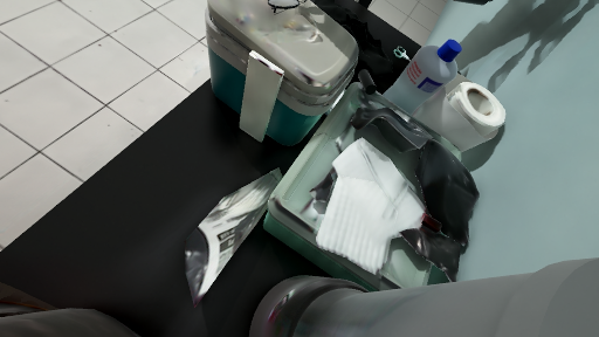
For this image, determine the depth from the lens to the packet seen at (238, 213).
44.3 centimeters.

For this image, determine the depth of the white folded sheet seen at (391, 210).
39.6 centimeters.

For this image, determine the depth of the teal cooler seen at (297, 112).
44.7 centimeters.

